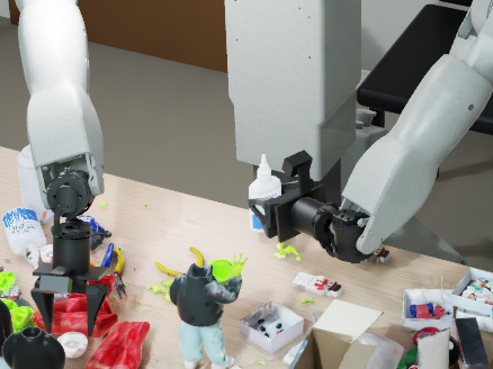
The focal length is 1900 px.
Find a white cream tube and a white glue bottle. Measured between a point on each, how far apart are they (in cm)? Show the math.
White cream tube: at (429, 358), depth: about 275.7 cm
White glue bottle: at (266, 181), depth: about 309.7 cm
Gap across the image: about 35.1 cm
Depth gap = 309.7 - 275.7 = 34.0 cm
Distance = sqrt(gap across the image^2 + depth gap^2) = sqrt(35.1^2 + 34.0^2) = 48.9 cm
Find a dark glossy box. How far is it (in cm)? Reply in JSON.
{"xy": [464, 327], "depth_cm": 289.1}
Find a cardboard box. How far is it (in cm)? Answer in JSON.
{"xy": [338, 358], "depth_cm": 270.2}
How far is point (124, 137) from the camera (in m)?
4.77
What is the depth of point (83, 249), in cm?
284.7
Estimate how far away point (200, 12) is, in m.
4.94
